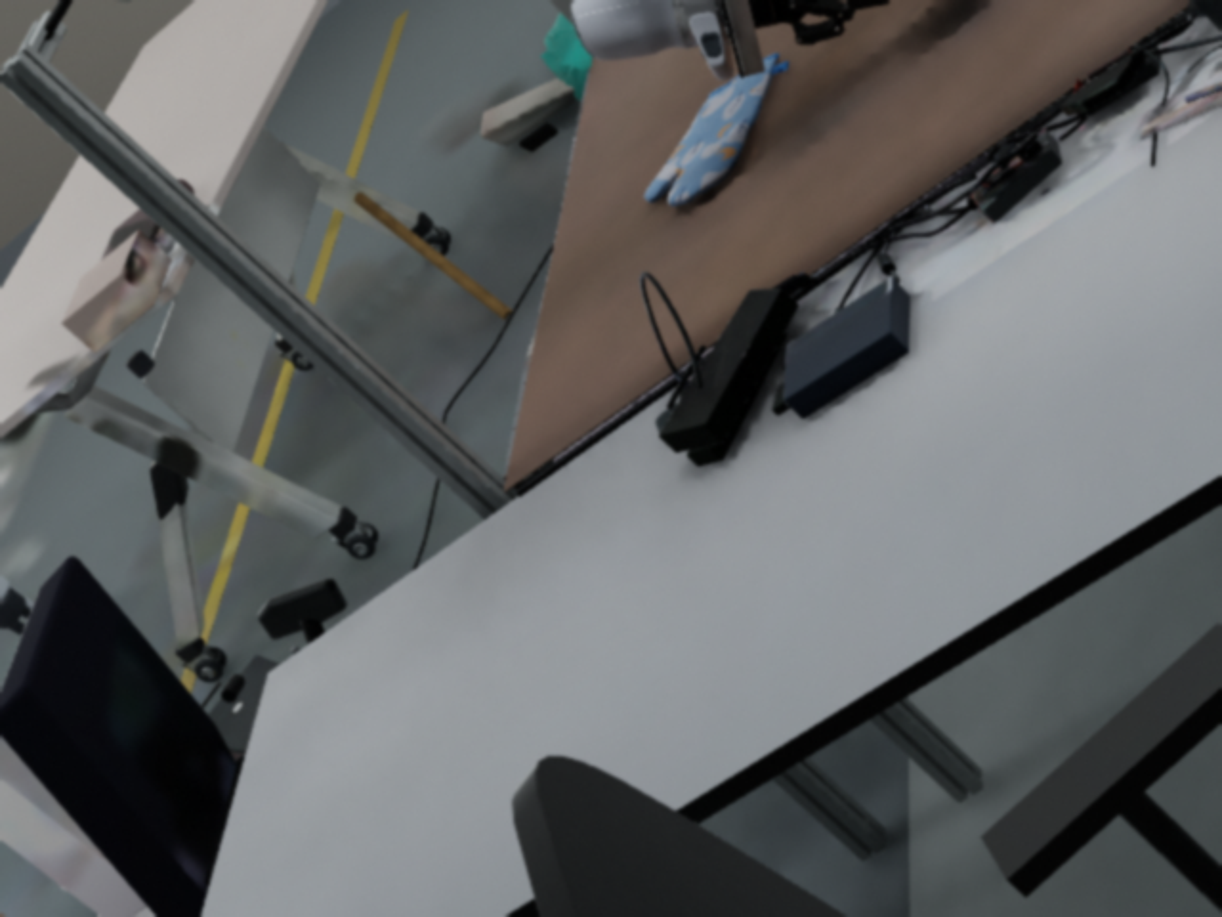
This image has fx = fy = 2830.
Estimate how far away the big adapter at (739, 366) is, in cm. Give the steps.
Real span ≈ 6.9 cm
Edges: (712, 349), (763, 381)
Span in the image = √((763 - 712)² + (381 - 349)²) = 60 px
Depth = focal length × real span / span in the image = 2830 × 6.9 / 60 = 325.4 cm
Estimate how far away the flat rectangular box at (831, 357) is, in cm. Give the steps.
Real span ≈ 15.6 cm
Edges: (784, 389), (910, 307)
Span in the image = √((910 - 784)² + (389 - 307)²) = 150 px
Depth = focal length × real span / span in the image = 2830 × 15.6 / 150 = 294.3 cm
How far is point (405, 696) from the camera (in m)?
3.214
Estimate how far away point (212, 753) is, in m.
4.073
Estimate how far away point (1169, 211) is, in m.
2.706
